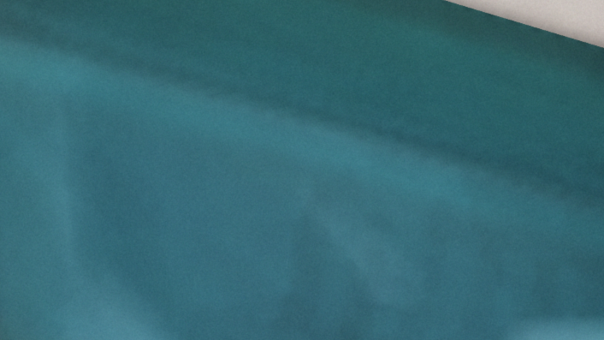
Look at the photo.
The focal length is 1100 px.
is pixel x=61, y=229 further away than 30cm from cam
Answer in JSON.
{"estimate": false}
Give me the depth of pixel x=133, y=192. I need it in cm. Answer in JSON.
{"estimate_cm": 15.3}
Estimate the camera's range to pixel x=501, y=92. I need it in cm. Answer in JSON.
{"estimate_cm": 15.0}
Looking at this photo, what's the depth of pixel x=403, y=327? I need it in cm. Answer in JSON.
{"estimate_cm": 15.6}
Estimate the true distance between pixel x=252, y=320 and pixel x=146, y=325. I need it in cm. Answer in JSON.
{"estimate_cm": 1.5}
What distance is there between pixel x=133, y=192 and pixel x=403, y=327? I need it in cm. Answer in JSON.
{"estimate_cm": 4.2}
How far away does pixel x=397, y=314 sit from the point where this was shot? I need it in cm. Answer in JSON.
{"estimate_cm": 15.6}
